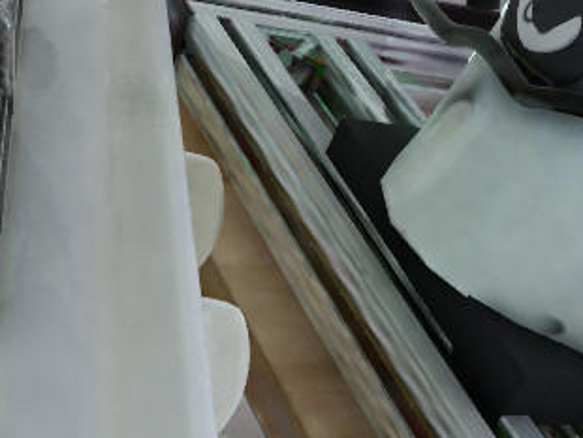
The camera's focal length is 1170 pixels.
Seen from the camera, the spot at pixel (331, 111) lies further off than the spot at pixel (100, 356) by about 40 centimetres.
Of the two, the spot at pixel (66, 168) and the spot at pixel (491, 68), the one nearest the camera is the spot at pixel (66, 168).
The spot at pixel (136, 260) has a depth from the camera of 29 centimetres.
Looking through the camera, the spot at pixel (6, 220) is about 31 centimetres away.
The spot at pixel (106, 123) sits 35 centimetres from the camera.
